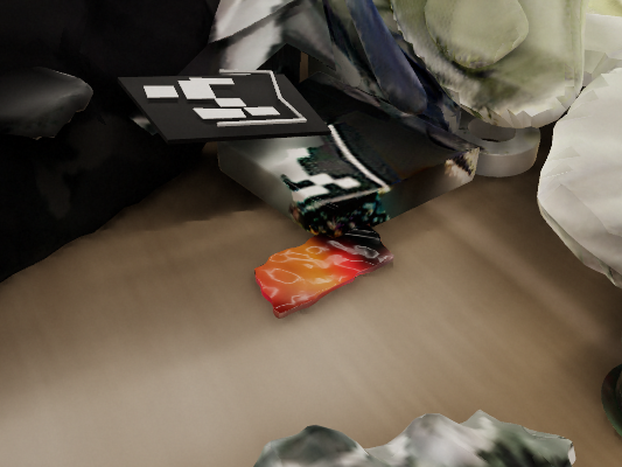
Find the distance between point (386,35) and the camera. Report lengths in centimetres.
34.6 centimeters.
Can you measure the orange sachet at (303,276) to point (106,164), in centimetres?
10.1 centimeters.
Taking 10 centimeters as the threshold, is the orange sachet at (303,276) beyond it from the camera?
Yes.
Along the optical axis, what's the offset from point (405,320) to point (456,41), in centimetres?
4.3 centimeters.
Need the camera-distance difference: point (294,16) minus point (106,164). Report lengths in centimetres.
5.3 centimeters.
How far from the camera would you say point (7,172) is, in centimetres?
28.1 centimeters.
what is distance of point (425,285) to the camera
Report lengths in centimetres.
30.6 centimeters.
